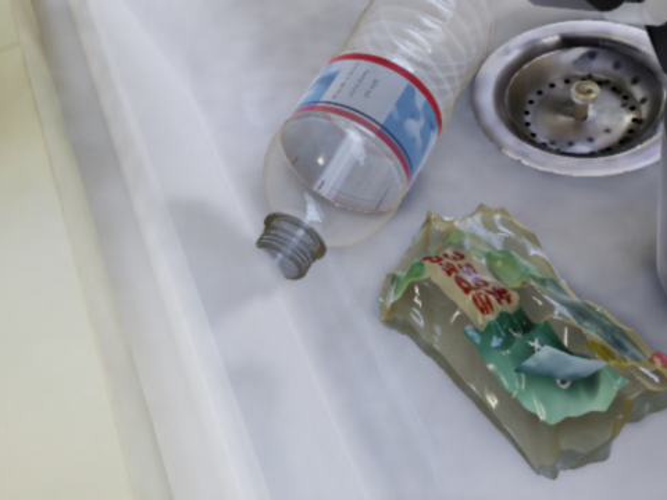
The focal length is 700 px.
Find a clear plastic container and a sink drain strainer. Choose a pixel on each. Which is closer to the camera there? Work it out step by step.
Clear plastic container: at (377, 153), depth ~ 30.9 cm
Sink drain strainer: at (617, 93), depth ~ 39.4 cm
Comparison: 30.9 < 39.4
Closer: clear plastic container
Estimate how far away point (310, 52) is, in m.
0.428
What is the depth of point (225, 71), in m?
0.416
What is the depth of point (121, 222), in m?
0.194
